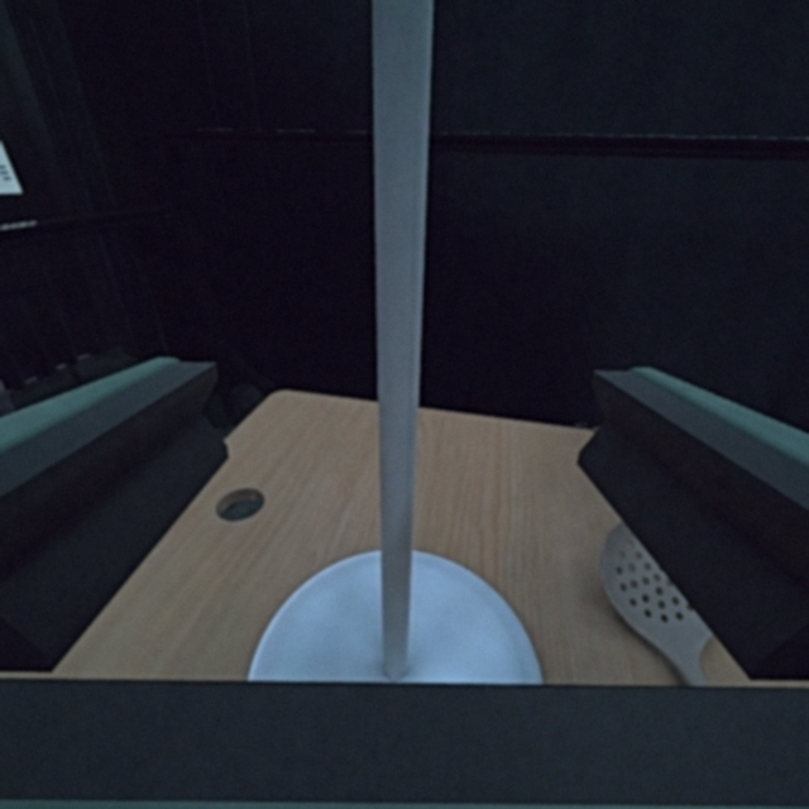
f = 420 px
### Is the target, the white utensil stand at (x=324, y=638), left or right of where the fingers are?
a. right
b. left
b

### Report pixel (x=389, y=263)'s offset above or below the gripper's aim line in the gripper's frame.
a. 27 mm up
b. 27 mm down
a

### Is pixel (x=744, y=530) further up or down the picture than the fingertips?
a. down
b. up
a

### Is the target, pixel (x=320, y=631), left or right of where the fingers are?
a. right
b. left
b

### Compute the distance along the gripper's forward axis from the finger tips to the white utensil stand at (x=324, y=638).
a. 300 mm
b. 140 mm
b

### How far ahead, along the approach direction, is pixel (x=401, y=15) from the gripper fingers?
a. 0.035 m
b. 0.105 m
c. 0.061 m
c

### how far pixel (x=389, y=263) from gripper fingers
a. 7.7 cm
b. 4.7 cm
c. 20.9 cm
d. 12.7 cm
a

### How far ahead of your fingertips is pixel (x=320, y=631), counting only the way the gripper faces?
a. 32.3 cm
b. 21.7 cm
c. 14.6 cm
c

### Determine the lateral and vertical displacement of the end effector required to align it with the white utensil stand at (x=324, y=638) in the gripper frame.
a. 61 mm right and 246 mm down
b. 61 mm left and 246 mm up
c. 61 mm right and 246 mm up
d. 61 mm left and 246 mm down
d

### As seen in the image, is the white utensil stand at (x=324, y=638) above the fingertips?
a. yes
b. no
b

